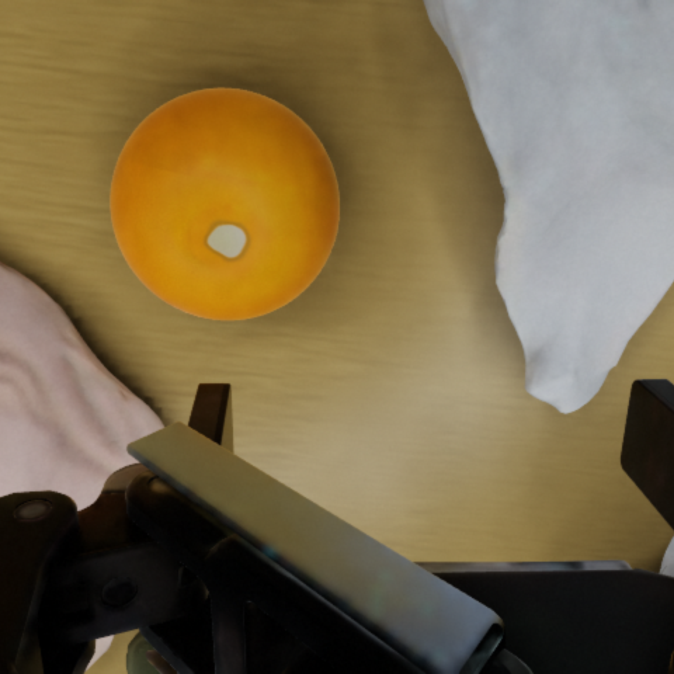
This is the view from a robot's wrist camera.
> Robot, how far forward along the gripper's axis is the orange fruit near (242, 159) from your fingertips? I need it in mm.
Roughly 59 mm ahead of the tips.
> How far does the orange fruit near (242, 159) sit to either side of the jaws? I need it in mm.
43 mm to the left.
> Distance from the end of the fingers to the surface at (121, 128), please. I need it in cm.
It's 15.7 cm.
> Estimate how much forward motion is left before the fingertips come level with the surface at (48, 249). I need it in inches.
Still 4.9 in.
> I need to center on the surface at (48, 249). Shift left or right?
From what I can see, left.
